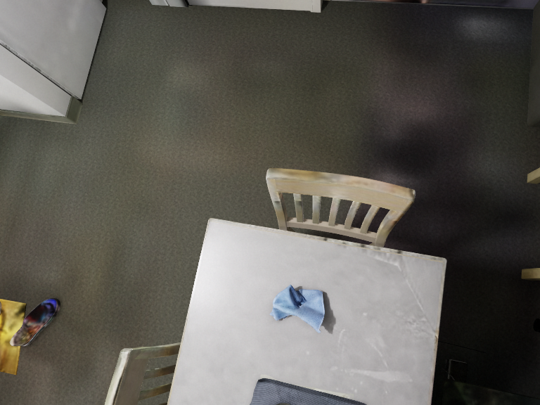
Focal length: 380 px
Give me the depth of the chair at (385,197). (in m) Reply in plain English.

Close to 1.11 m.

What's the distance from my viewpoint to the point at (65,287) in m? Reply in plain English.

I'd say 2.12 m.

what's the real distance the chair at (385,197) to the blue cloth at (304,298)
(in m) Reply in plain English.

roughly 0.39 m

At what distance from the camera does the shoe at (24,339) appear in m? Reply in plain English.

2.02 m or so.

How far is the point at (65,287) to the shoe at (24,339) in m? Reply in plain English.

0.32 m

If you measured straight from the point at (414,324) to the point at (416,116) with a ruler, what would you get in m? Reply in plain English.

Roughly 1.26 m.

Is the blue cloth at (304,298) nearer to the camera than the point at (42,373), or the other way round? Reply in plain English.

The blue cloth at (304,298).

